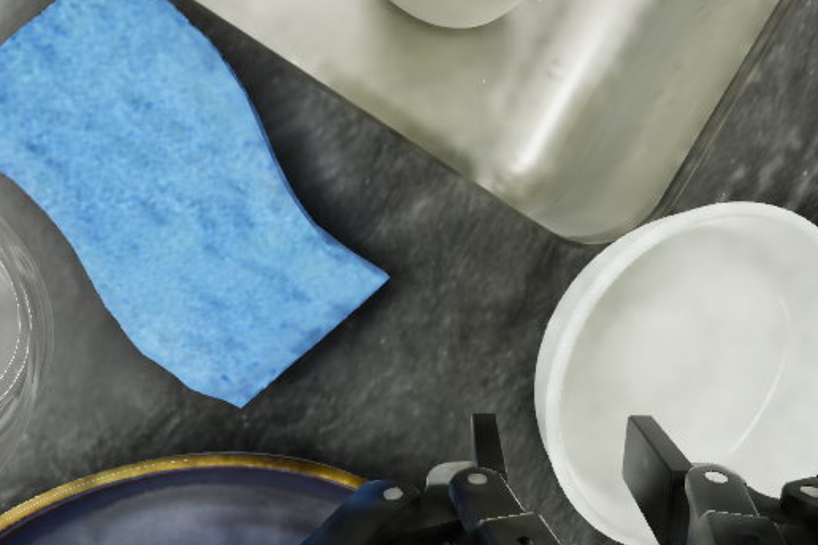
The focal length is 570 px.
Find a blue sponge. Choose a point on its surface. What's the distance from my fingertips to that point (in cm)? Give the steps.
Where the fingertips would meet: at (559, 445), depth ≈ 17.3 cm
Blue sponge: at (97, 94), depth ≈ 16.1 cm
Ahead = object depth - fingertip depth = 16.1 - 17.3 = -1.2 cm
Right of the fingertips ≈ -13.2 cm
Down from the fingertips ≈ -10.1 cm
Straight-line distance = √(ahead² + right² + down²) = √((-1.2)² + (-13.2)² + (-10.1)²) = 16.7 cm
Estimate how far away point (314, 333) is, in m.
0.19
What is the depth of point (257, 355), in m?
0.19
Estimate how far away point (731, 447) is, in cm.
26.1
